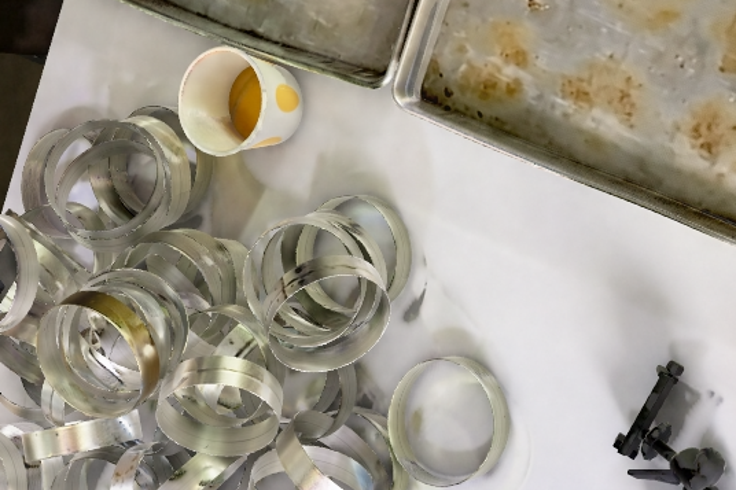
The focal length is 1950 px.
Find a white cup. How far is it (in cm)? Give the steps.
Position in the image: (236, 88)
Endpoints: (178, 111), (297, 83)
Apparent size = √((297 - 178)² + (111 - 83)²) = 122 px
Real size ≈ 13.0 cm
Depth = focal length × real size / apparent size = 1950 × 13.0 / 122 = 207.8 cm
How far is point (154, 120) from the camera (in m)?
2.13
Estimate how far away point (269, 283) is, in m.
2.00
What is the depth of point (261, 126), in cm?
203.6
